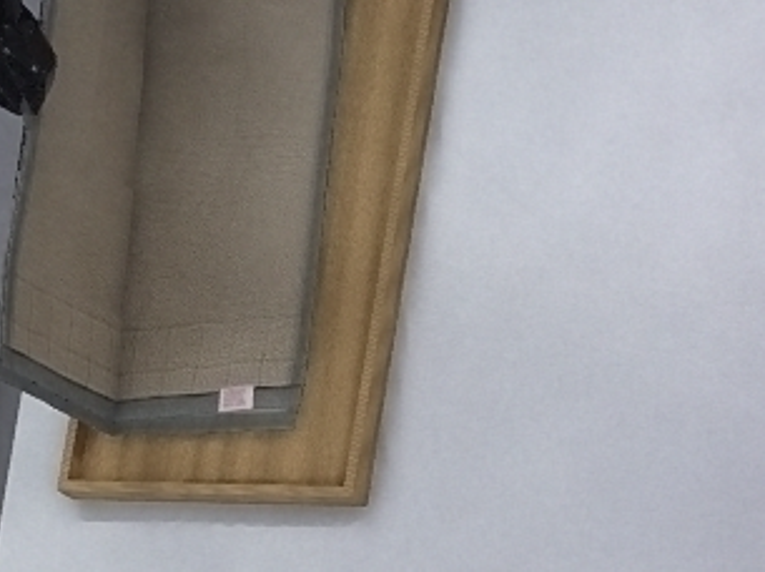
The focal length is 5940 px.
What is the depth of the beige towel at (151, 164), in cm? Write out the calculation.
Real size ≈ 24.5 cm
Endpoints: (22, 149), (328, 185)
Apparent size = √((328 − 22)² + (185 − 149)²) = 308 px
Distance = focal length × real size / apparent size = 5940 × 24.5 / 308 = 472.5 cm
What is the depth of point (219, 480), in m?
4.524
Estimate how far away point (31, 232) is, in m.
4.507
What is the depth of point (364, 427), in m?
4.456
